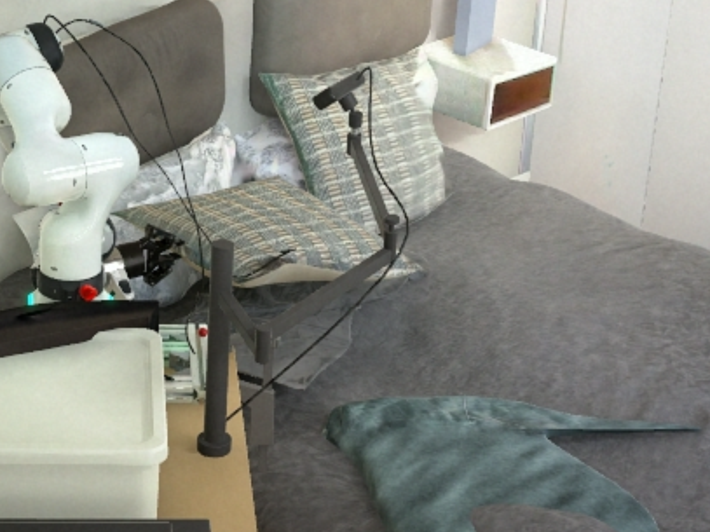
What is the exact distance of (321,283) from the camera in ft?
14.47

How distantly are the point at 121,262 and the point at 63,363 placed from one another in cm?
68.5

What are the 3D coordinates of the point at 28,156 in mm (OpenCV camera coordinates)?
(-566, -191, 3489)

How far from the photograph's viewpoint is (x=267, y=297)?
14.224ft

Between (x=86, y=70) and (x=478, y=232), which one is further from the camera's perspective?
(x=478, y=232)

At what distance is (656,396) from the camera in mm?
4185

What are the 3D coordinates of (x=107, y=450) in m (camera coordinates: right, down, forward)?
(-0.381, 0.285, 3.097)

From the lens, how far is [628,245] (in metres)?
4.89

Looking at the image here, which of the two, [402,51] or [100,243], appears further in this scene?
[402,51]

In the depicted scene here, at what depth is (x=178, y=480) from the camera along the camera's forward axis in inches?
132.29

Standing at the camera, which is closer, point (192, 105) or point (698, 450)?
point (698, 450)

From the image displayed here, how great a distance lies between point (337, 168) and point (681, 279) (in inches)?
34.21

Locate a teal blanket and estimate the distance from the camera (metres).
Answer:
[443, 457], 3.875 metres

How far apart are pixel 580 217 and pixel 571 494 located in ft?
4.45

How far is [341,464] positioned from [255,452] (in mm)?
180

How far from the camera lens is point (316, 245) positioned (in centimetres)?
418.2

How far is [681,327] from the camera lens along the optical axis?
4514 mm

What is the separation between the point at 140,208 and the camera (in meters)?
4.29
